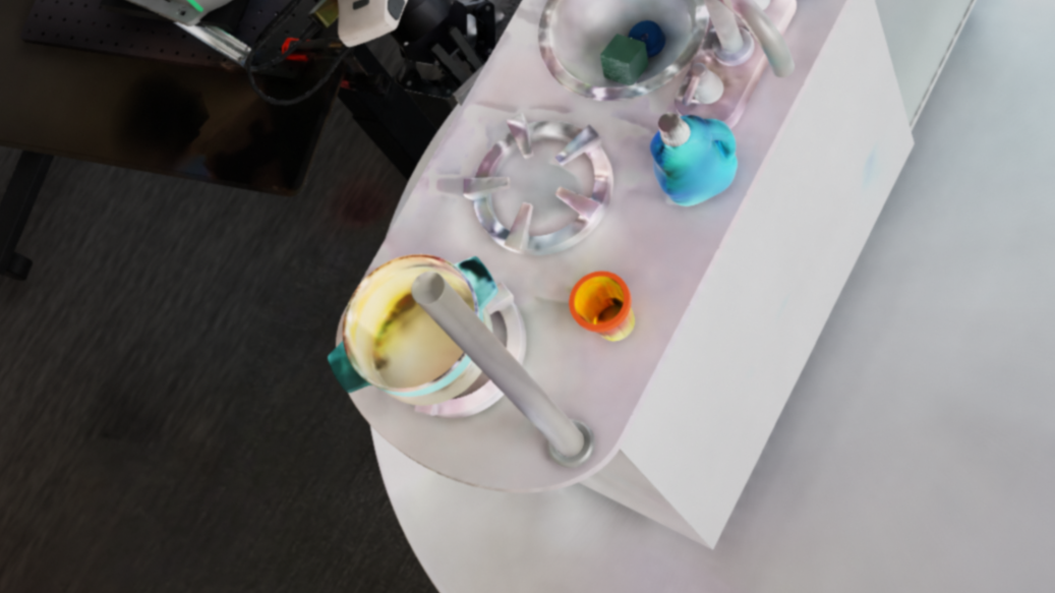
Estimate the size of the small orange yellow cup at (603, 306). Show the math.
Real size ≈ 5.3 cm
Opposite edges: (591, 331), (619, 276)
Apparent size = √((619 − 591)² + (331 − 276)²) = 62 px
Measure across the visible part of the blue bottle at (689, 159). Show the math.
Real size ≈ 7.7 cm
Opposite edges: (655, 177), (734, 137)
Apparent size = √((734 − 655)² + (177 − 137)²) = 89 px
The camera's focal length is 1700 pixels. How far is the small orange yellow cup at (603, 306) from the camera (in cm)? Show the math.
Depth = focal length × real size ÷ apparent size = 1700 × 5.3 ÷ 62 = 145.3 cm
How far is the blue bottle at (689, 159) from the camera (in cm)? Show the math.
Depth = focal length × real size ÷ apparent size = 1700 × 7.7 ÷ 89 = 147.1 cm
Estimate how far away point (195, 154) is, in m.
2.197
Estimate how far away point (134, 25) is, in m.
2.314
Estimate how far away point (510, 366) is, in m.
1.286
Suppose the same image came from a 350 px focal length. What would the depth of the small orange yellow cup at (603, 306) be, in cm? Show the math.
Depth = focal length × real size ÷ apparent size = 350 × 5.3 ÷ 62 = 29.9 cm
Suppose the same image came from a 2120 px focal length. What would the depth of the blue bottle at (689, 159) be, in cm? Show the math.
Depth = focal length × real size ÷ apparent size = 2120 × 7.7 ÷ 89 = 183.4 cm
